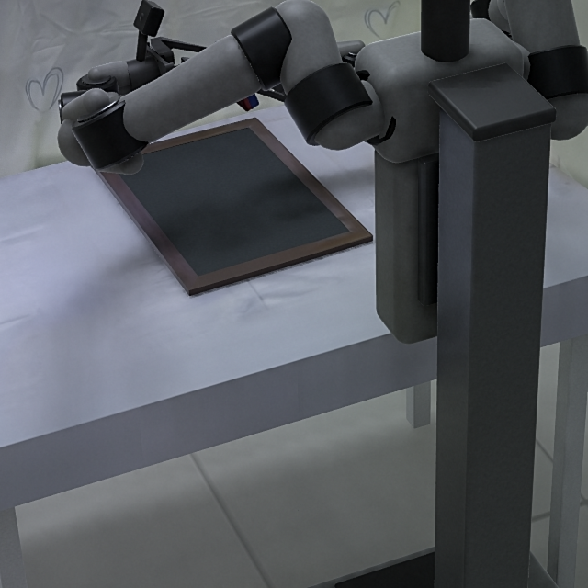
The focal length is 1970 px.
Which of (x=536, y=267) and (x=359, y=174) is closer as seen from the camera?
(x=536, y=267)

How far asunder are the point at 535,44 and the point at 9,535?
99.5cm

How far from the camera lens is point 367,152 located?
10.357 feet

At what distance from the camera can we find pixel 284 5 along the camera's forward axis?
2.42m

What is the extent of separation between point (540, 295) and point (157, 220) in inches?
29.54

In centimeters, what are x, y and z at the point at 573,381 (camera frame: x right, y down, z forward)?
(43.0, 13.5, 303.3)

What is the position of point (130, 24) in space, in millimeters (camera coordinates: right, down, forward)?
(-263, -434, 3174)

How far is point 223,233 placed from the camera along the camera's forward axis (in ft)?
9.72

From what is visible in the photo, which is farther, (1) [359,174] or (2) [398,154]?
(1) [359,174]

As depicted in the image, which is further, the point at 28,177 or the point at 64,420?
the point at 28,177

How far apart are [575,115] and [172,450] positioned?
0.73 meters

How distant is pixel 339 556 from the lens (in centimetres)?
347.0

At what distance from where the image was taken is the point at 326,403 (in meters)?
2.80

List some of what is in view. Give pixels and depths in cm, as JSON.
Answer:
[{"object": "brown framed black chalkboard", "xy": [214, 213], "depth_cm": 300.7}]

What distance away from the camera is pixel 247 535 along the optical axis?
11.557 ft

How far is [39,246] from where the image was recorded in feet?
9.75

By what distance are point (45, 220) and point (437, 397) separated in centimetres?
74.8

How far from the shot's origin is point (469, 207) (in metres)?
2.36
